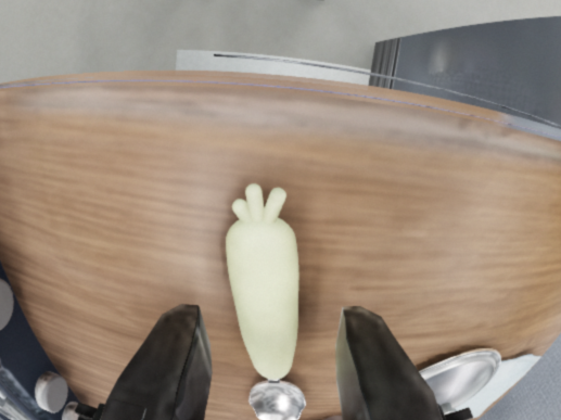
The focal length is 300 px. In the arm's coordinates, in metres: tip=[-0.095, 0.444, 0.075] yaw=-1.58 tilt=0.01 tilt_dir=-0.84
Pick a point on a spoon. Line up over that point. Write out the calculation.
Spoon: at (268, 283)
Spot straight below the gripper: (274, 316)
Gap right in the image ≈ -0.002 m
Gap up in the image ≈ 0.015 m
Image right, in the arm's axes = (cos(yaw), sin(yaw)) = (cos(-1.58), sin(-1.58)) = (-0.009, -1.000)
Image up, in the arm's axes = (-sin(yaw), cos(yaw)) = (1.000, -0.009)
Move = gap right * image right + gap up * image up = -0.002 * (-0.009, -1.000) + 0.015 * (1.000, -0.009) = (0.015, 0.002) m
New position = tip + move = (-0.095, 0.444) + (0.015, 0.002) = (-0.080, 0.446) m
Distance to move = sqrt(0.015^2 + 0.002^2) = 0.015 m
Already lined up (within 0.02 m)? 0.015 < 0.02, so yes
